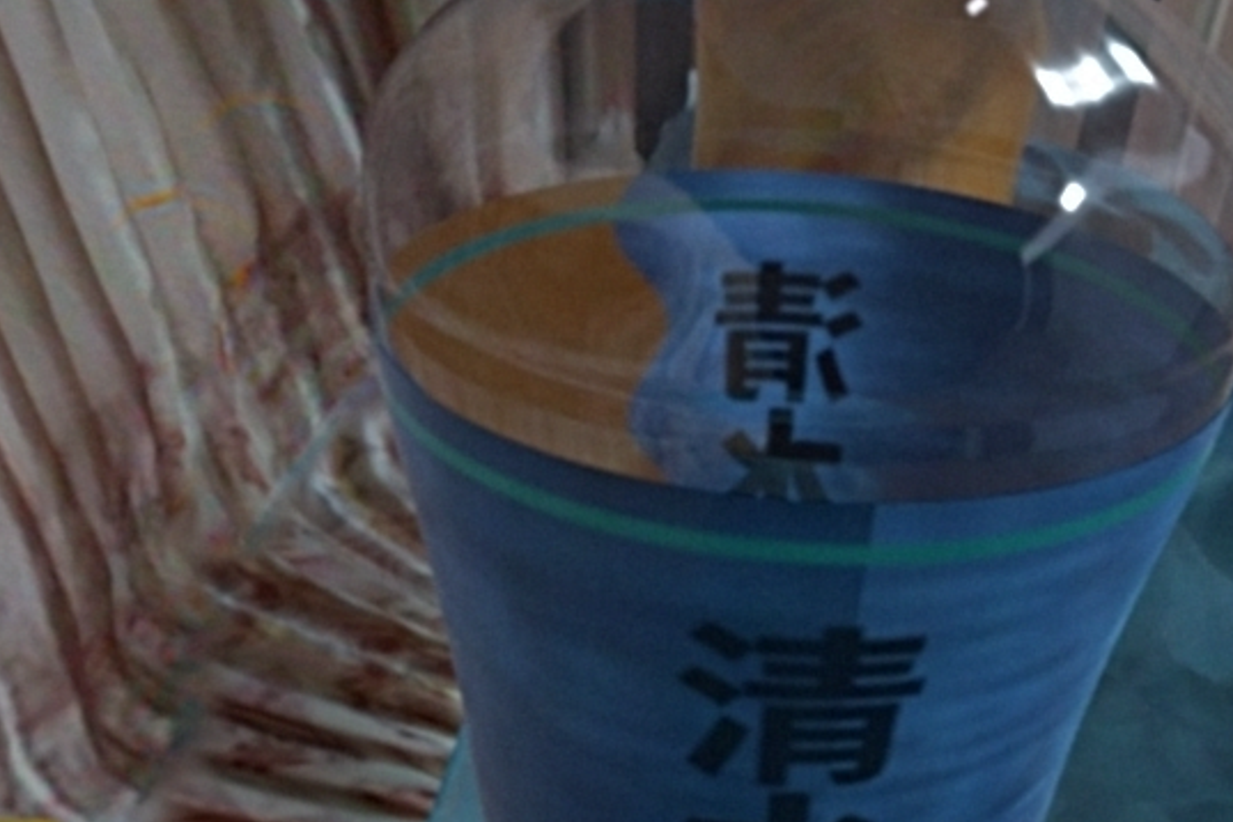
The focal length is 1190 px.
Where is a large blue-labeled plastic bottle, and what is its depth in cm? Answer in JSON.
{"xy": [724, 267], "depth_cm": 8.3}
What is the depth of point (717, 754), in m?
0.11
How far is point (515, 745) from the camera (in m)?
0.12
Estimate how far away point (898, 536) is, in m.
0.09
